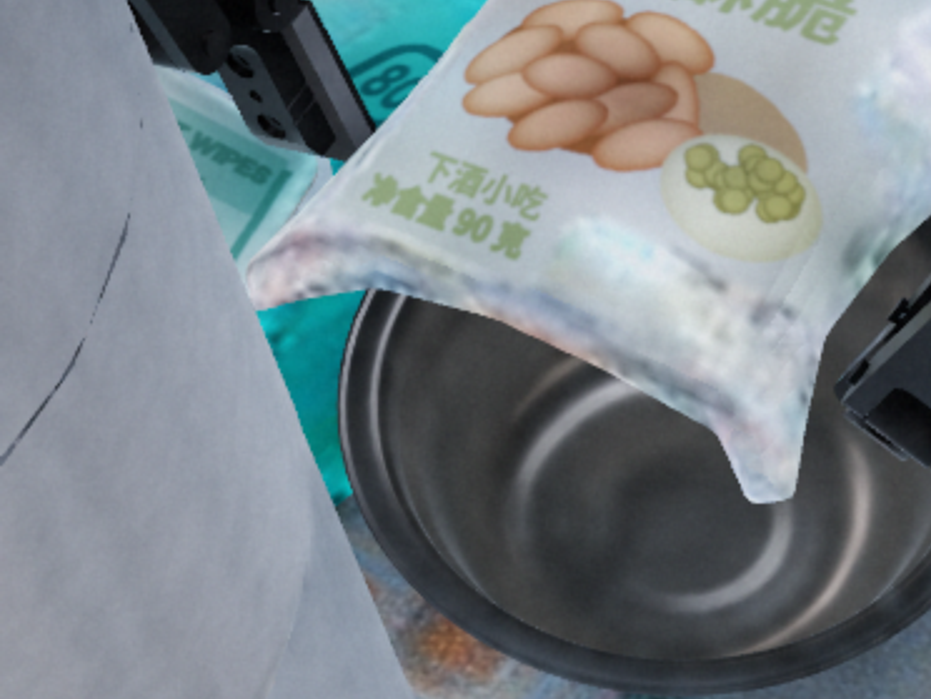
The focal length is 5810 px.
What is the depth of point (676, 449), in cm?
116.0
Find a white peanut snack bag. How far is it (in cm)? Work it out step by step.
Location: (619, 78)
Endpoints: (450, 46), (865, 280)
Size in pixels = √((865 − 450)² + (280 − 46)²) = 476 px
Real size ≈ 9.1 cm
Depth = focal length × real size ÷ size in pixels = 5810 × 9.1 ÷ 476 = 111.1 cm
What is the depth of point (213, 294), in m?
0.551
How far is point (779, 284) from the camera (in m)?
1.057
